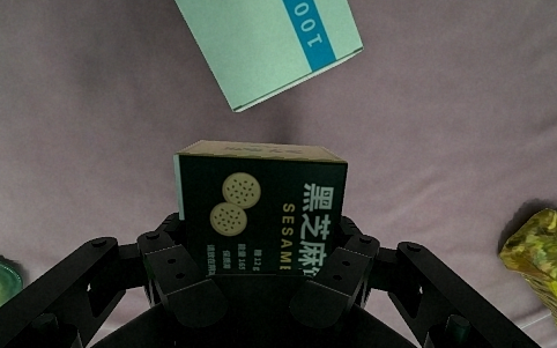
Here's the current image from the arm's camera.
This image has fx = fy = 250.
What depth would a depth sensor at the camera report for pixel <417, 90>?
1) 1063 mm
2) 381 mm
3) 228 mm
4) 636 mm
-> 3)
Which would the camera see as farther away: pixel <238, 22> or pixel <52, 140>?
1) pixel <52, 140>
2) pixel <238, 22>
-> 1)
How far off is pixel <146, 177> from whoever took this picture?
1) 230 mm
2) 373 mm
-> 1)
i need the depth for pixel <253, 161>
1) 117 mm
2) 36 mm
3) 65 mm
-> 1)
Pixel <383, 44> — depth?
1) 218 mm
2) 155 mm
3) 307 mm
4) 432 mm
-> 1)
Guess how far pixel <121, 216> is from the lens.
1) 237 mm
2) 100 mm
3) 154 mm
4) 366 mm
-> 1)
